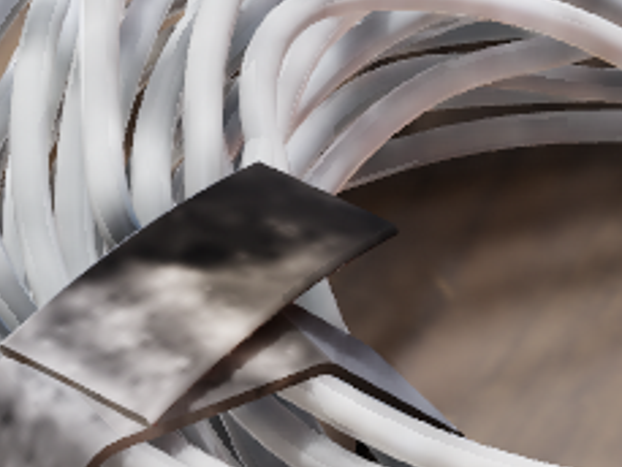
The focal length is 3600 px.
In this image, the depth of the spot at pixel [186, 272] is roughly 35 cm.
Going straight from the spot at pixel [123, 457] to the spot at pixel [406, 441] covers 3 cm.
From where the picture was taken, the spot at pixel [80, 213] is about 38 cm away.
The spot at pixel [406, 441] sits 34 cm from the camera.
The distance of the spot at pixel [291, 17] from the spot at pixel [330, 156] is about 3 cm.
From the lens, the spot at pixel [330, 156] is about 42 cm away.
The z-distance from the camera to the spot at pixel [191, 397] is 34 cm.
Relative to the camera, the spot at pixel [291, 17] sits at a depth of 39 cm.
